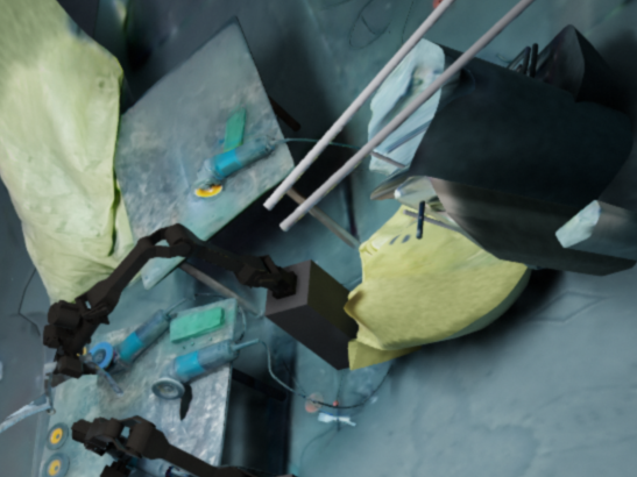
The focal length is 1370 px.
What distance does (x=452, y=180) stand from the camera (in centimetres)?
330.1

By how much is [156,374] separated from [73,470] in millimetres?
355

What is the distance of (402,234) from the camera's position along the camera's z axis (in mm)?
3564

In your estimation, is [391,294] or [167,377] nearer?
[391,294]

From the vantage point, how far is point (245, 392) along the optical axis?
4.113 meters

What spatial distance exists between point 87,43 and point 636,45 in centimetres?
185.5

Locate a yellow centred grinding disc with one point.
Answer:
[50, 462]

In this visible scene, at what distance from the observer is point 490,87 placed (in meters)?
3.355

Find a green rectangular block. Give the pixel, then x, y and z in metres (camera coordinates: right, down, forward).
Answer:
[181, 334], at (-0.381, 0.267, 3.805)

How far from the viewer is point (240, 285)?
434.0 centimetres

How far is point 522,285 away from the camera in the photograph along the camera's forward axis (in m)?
3.595

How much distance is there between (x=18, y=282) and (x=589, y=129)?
2583 mm

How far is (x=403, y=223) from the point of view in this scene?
12.118ft

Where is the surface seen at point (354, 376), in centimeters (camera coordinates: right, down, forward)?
(10.3, 39.3, 390.1)

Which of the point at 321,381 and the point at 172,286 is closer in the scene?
the point at 321,381

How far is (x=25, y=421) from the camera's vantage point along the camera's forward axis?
4.869 meters

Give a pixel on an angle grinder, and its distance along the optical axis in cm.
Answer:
(192, 360), 367.9 cm

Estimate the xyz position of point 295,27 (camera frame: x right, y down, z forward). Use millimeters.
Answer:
(-82, -747, 4827)

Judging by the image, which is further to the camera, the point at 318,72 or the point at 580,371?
the point at 318,72

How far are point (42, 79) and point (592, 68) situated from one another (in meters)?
1.915
